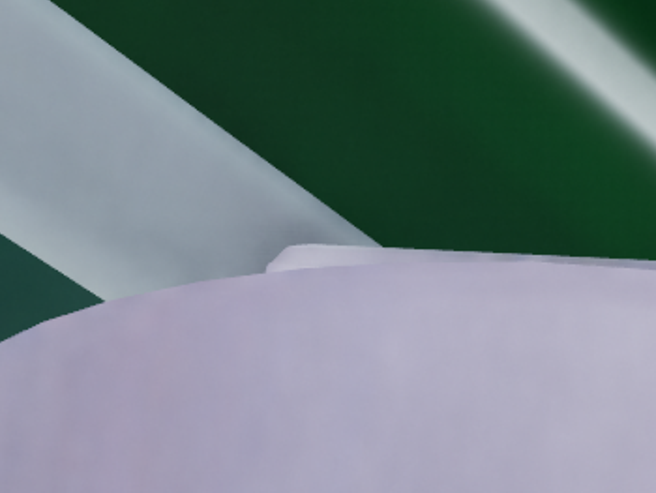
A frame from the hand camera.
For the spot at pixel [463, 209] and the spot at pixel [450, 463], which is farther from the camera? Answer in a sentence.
Measured from the camera, the farther of the spot at pixel [463, 209] and the spot at pixel [450, 463] is the spot at pixel [463, 209].
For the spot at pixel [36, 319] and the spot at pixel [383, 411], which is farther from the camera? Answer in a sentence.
Measured from the camera, the farther of the spot at pixel [36, 319] and the spot at pixel [383, 411] is the spot at pixel [36, 319].
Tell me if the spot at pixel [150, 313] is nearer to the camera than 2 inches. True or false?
False.
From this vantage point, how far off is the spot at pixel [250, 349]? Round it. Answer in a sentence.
The distance between the lens and the spot at pixel [250, 349] is 3 inches.
